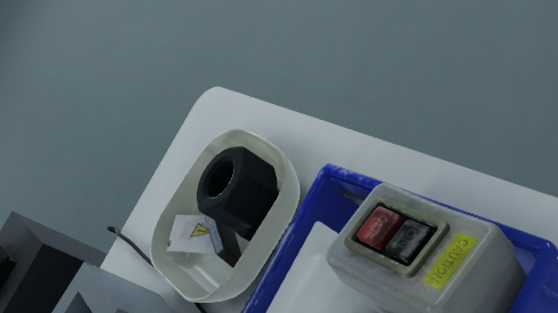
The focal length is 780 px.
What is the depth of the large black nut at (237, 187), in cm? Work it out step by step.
Physical span ≈ 6.0 cm
Opposite edges: (216, 220), (258, 156)
Span in pixels = sqrt((258 - 216)^2 + (220 - 156)^2) = 77 px
Distance = focal length * physical span / span in pixels = 780 * 6.0 / 77 = 60.8 cm
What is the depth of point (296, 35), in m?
2.191
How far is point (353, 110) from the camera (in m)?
1.879
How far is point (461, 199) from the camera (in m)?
0.513
